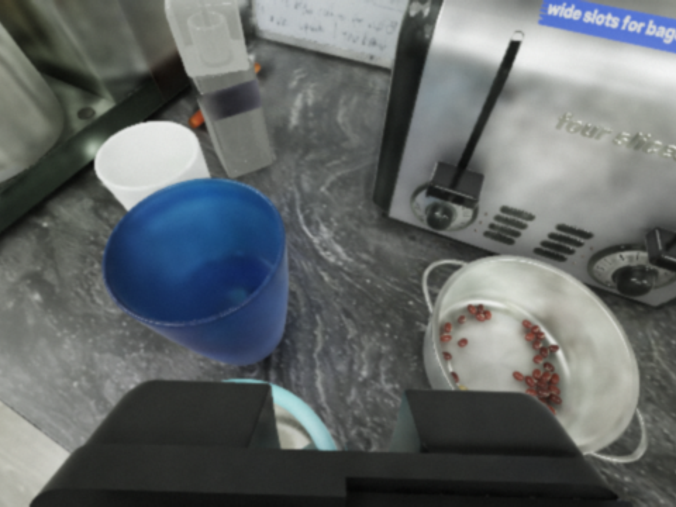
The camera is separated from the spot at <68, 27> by 31.8 centimetres.
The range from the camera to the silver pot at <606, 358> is 22.2 centimetres.
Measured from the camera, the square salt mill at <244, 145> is 32.6 centimetres away.
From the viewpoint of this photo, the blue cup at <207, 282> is 25.2 centimetres away.
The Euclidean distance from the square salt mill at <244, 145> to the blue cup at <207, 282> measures 14.4 centimetres.
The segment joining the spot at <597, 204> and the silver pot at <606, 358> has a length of 9.9 centimetres.
